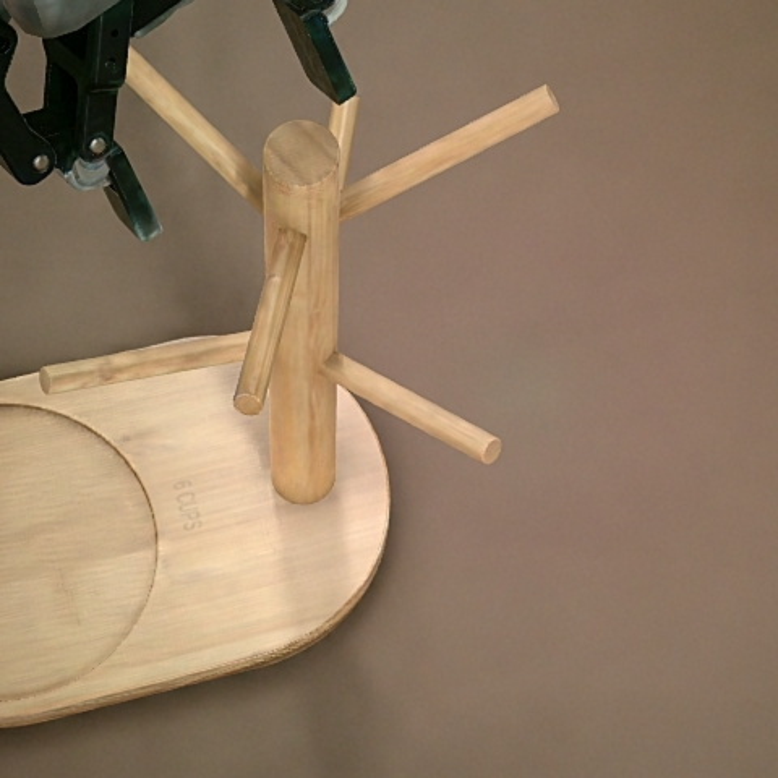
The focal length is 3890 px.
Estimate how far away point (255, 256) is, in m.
1.537
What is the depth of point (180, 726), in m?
1.463
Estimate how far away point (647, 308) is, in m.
1.536
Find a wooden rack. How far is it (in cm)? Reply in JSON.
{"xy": [206, 506], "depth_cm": 148.2}
